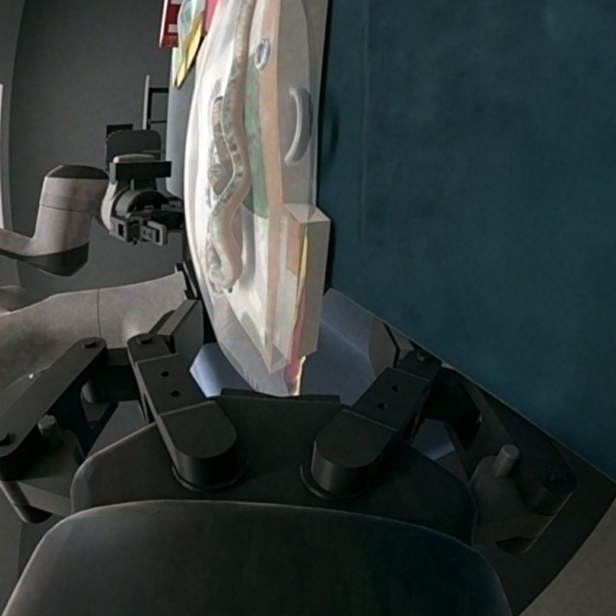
Depth-wise, of the point at (494, 367) and the clear bag seen at (257, 228), the nearer is the point at (494, 367).
Comparing how far the point at (520, 396) and the point at (301, 355) are from the camera, the nearer is the point at (520, 396).
Of the point at (451, 105) and the point at (584, 488), the shallower in depth is the point at (451, 105).
The estimated depth of the point at (448, 359) from the camera is 9.1 cm.
The point at (520, 277) sits 6.9 cm from the camera.
